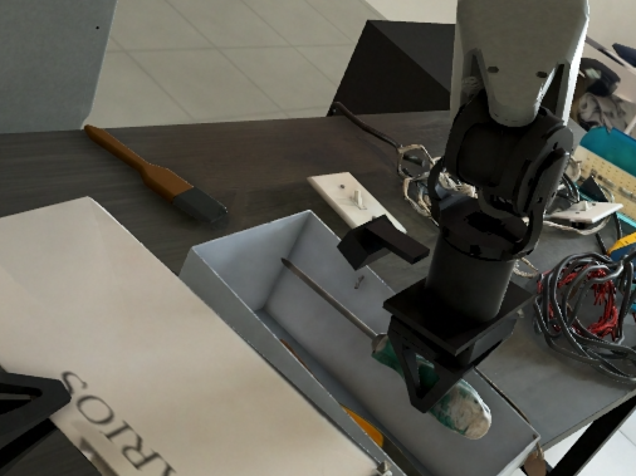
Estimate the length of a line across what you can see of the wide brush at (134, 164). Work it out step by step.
True size ≈ 16.9 cm
Edges: (88, 135), (220, 218)
Size in the image = √((220 − 88)² + (218 − 135)²) = 156 px
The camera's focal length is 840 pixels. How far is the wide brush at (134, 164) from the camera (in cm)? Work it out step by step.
Distance = focal length × true size / size in the image = 840 × 16.9 / 156 = 91.0 cm
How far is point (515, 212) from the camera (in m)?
0.542
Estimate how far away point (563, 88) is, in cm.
54.8
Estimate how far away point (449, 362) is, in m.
0.599
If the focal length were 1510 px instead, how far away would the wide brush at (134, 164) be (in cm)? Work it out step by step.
Distance = focal length × true size / size in the image = 1510 × 16.9 / 156 = 163.6 cm
